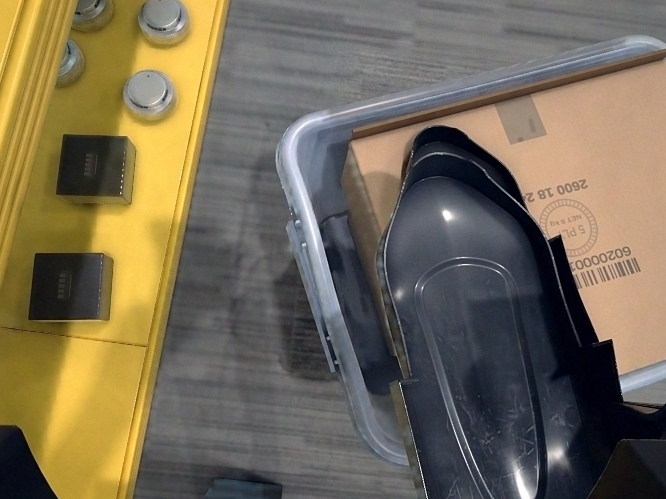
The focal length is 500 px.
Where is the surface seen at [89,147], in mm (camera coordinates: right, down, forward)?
(-426, -179, 867)

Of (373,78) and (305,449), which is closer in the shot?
(305,449)

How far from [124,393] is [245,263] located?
0.392 metres

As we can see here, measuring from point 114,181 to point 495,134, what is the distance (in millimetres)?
629

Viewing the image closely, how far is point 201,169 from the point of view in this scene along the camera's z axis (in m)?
1.168

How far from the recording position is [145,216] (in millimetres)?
906

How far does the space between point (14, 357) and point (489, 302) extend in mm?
820

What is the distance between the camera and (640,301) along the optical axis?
558 millimetres

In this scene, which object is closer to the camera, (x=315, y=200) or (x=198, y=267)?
(x=315, y=200)

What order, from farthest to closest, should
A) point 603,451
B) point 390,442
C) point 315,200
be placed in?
point 315,200
point 390,442
point 603,451

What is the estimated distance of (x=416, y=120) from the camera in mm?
580

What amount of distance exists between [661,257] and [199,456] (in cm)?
91.2

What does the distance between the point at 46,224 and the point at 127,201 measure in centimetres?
15.4

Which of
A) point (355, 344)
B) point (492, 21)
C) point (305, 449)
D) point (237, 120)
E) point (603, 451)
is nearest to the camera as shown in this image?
point (603, 451)

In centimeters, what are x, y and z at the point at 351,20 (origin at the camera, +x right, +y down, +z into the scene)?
(4.8, -58.6, 127.6)

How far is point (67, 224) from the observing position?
894 mm

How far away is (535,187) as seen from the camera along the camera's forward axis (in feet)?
1.901

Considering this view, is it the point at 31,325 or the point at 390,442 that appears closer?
the point at 390,442

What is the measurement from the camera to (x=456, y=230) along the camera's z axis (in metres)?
0.396

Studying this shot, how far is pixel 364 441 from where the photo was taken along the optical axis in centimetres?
57.6

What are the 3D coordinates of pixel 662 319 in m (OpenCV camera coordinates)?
(0.365, 0.078, 0.556)

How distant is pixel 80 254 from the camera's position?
2.718ft

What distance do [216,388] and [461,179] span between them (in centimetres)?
83.3
